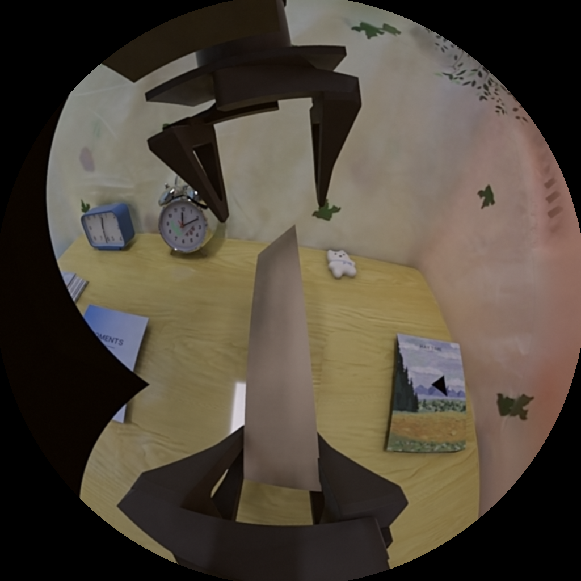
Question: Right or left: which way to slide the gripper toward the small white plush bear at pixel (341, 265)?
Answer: Right

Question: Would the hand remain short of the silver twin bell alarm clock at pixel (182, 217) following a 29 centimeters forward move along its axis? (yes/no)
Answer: No

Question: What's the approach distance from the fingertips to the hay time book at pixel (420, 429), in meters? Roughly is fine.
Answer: Approximately 0.07 meters

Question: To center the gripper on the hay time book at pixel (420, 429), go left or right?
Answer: Right

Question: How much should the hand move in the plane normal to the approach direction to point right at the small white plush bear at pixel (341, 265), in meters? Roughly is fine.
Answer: Right 0.10 meters, up 0.12 meters

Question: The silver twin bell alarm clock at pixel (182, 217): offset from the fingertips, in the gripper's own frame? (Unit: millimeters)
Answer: Left 179 millimeters, up 201 millimeters, forward 217 millimeters

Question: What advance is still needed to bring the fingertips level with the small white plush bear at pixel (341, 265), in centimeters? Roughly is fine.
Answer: Approximately 28 centimeters

